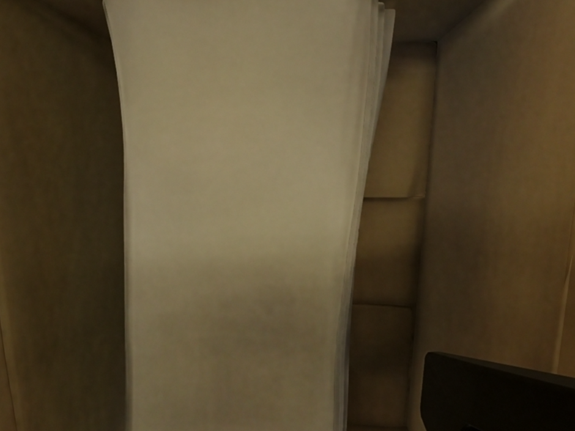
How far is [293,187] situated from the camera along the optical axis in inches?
5.34

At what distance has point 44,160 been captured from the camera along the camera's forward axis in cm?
13.3

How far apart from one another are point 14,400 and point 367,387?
0.566 ft

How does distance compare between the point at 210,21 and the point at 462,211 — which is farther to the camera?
the point at 462,211

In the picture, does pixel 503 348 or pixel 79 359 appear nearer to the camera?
pixel 503 348

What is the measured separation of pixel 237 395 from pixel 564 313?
10.6cm

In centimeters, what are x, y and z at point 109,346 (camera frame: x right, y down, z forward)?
(-8.5, 6.3, 18.0)

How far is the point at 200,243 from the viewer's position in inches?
5.42

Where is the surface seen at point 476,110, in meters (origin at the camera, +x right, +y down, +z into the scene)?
(0.066, -0.037, 0.151)

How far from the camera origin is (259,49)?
4.79 inches

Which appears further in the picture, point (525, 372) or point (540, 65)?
point (540, 65)

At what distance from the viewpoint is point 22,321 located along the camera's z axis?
0.397 ft

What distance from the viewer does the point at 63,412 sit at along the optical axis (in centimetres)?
14.3

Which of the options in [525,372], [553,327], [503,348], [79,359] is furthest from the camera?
[79,359]

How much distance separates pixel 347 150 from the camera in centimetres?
13.3

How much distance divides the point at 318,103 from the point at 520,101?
57mm

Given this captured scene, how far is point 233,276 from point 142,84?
0.234ft

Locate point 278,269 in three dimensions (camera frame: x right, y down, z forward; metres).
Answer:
(-0.004, 0.019, 0.141)

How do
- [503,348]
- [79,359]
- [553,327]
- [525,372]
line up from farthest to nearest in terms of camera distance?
[79,359]
[503,348]
[553,327]
[525,372]

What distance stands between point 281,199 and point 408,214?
0.098 metres

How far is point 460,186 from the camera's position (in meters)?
0.164

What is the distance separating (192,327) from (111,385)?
7.4 cm

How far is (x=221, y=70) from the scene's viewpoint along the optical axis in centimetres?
12.4
